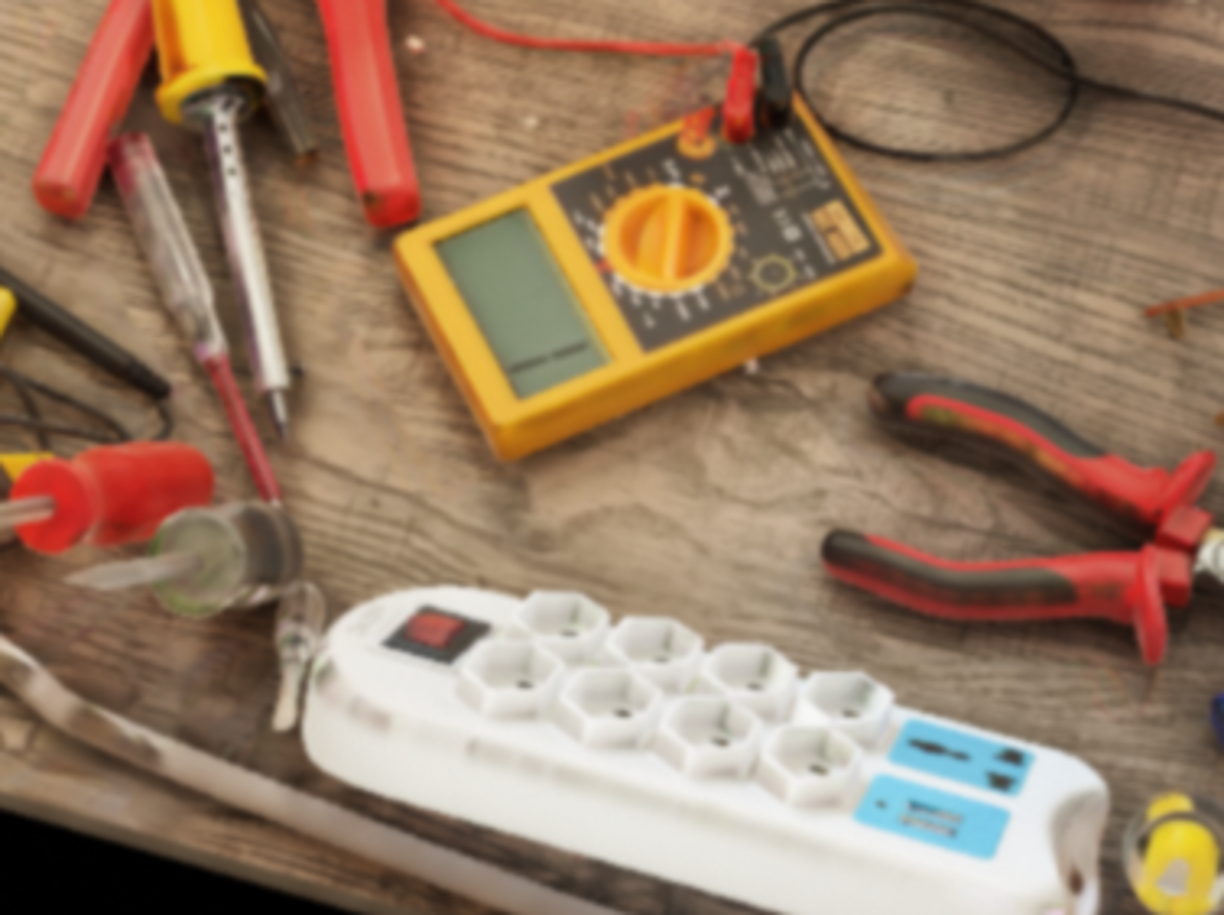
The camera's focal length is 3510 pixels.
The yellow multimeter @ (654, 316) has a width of 73 millimetres.
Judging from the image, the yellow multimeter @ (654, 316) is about 127 millimetres long.
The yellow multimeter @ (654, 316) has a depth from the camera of 966 millimetres.
